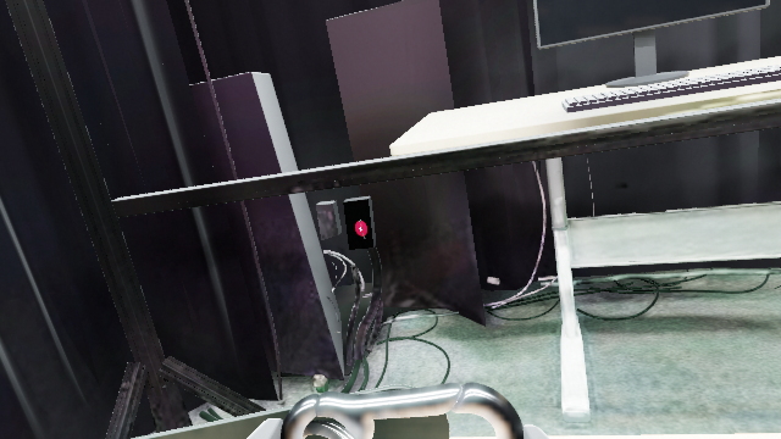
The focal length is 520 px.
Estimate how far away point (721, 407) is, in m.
1.239
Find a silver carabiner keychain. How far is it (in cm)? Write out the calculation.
Pixel: (408, 400)
Endpoints: (290, 410), (516, 410)
Apparent span = 516 - 290 = 226 px
True span ≈ 4.3 cm
Depth = focal length * true span / apparent span = 520 * 4.3 / 226 = 9.9 cm
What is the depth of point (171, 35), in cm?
130.6
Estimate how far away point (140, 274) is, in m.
1.506
